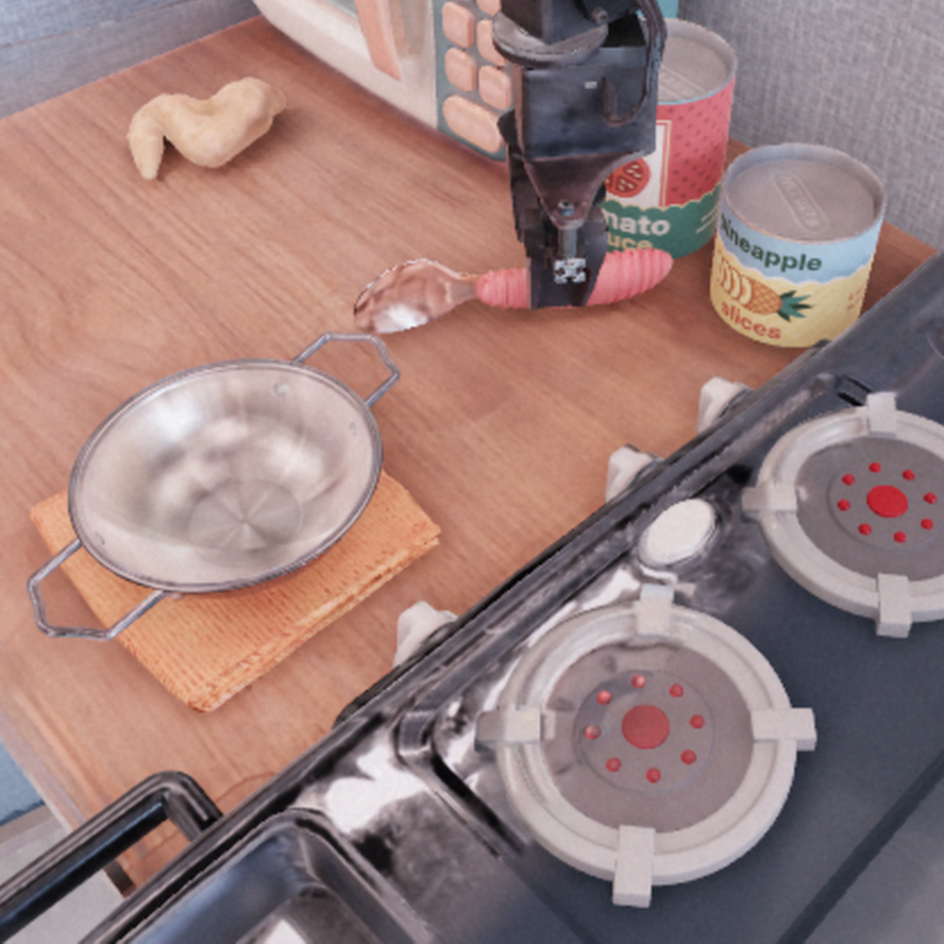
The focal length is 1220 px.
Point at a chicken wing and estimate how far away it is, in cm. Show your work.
Position in the image: (239, 125)
Edge pixels: (129, 143), (279, 112)
Span in pixels = sqrt((279 - 129)^2 + (143 - 112)^2) = 153 px
True span ≈ 6.9 cm
Distance = focal length * true span / span in pixels = 1220 * 6.9 / 153 = 55.0 cm
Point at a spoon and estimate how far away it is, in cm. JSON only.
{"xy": [423, 300], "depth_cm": 49.7}
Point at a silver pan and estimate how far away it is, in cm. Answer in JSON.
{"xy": [146, 479], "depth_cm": 41.9}
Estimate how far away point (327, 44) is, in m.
0.619
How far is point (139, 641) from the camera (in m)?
0.386
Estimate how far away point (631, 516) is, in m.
0.380
